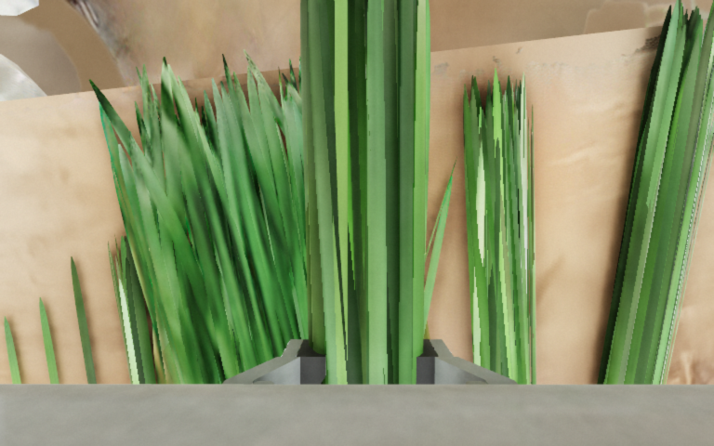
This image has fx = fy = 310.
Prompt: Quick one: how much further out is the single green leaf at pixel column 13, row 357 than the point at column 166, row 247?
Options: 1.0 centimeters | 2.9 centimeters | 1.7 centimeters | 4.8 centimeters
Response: 2.9 centimeters

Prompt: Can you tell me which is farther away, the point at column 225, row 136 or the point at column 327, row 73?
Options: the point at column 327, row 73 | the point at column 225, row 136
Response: the point at column 225, row 136

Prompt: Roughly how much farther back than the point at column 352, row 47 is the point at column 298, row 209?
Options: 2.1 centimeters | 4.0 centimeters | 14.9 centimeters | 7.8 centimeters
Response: 7.8 centimeters

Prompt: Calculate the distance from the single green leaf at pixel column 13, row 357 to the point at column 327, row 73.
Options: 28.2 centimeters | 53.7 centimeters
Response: 28.2 centimeters

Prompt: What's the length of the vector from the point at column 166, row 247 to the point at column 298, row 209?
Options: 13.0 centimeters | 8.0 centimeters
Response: 8.0 centimeters

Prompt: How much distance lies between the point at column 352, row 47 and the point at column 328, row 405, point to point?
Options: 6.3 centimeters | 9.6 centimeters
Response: 9.6 centimeters

